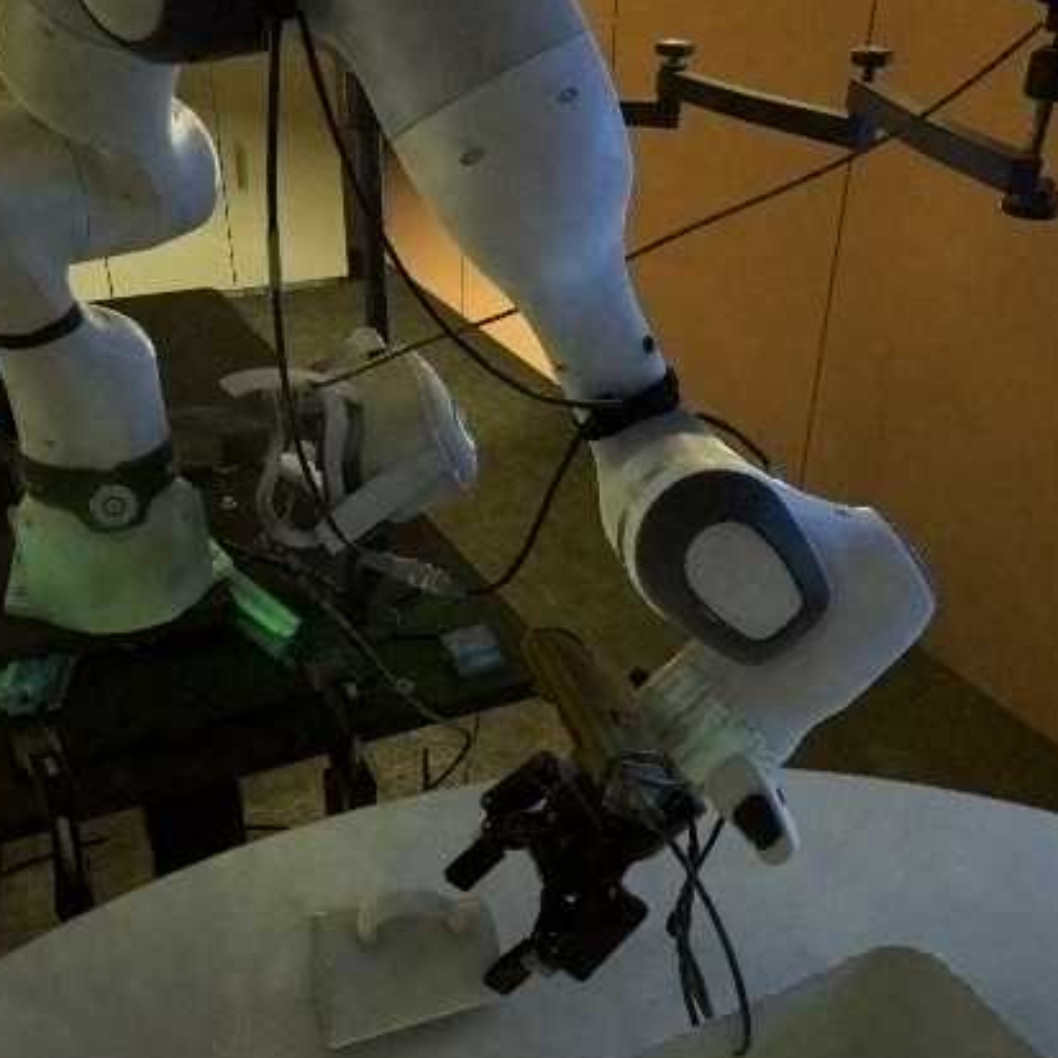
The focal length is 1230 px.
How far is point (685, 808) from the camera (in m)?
0.712
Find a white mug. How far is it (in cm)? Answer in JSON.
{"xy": [406, 984], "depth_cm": 72.0}
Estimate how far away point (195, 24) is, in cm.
56.2
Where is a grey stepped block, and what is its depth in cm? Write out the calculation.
Pixel: (475, 657)
Edges: (446, 659), (495, 643)
Span in the image = √((495 - 446)² + (659 - 643)²) = 52 px
True span ≈ 4.5 cm
Depth = focal length × true span / span in the image = 1230 × 4.5 / 52 = 106.4 cm
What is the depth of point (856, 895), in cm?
86.6
